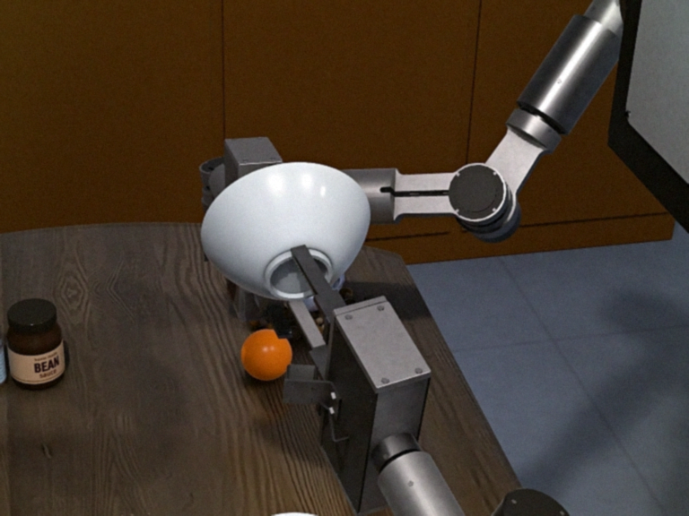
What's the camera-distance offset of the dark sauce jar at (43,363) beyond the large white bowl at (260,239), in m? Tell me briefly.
Roughly 0.40 meters.

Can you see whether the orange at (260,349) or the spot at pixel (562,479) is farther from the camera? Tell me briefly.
It would be the spot at pixel (562,479).

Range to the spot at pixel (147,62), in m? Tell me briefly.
The depth is 2.75 meters.

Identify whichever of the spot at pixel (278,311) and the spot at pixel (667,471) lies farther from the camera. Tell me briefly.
The more distant is the spot at pixel (667,471).

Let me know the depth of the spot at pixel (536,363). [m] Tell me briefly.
Looks like 2.85 meters.

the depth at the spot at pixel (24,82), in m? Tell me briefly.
2.71 meters from the camera.

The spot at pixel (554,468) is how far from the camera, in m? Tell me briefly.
It's roughly 2.55 meters from the lens.

